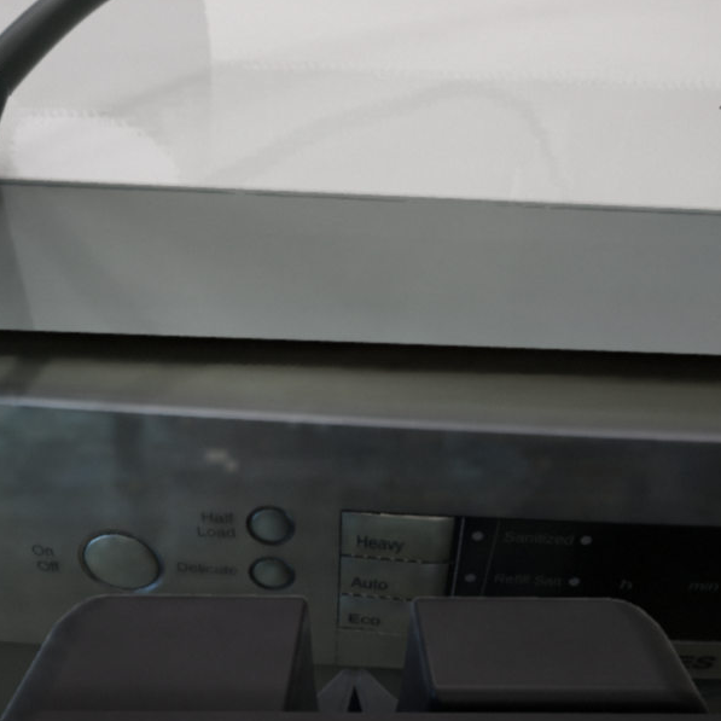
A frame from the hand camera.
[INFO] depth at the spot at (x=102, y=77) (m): 0.191
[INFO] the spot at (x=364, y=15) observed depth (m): 0.310
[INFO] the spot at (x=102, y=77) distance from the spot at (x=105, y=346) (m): 0.087
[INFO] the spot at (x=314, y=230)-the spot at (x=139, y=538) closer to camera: spot at (x=314, y=230)
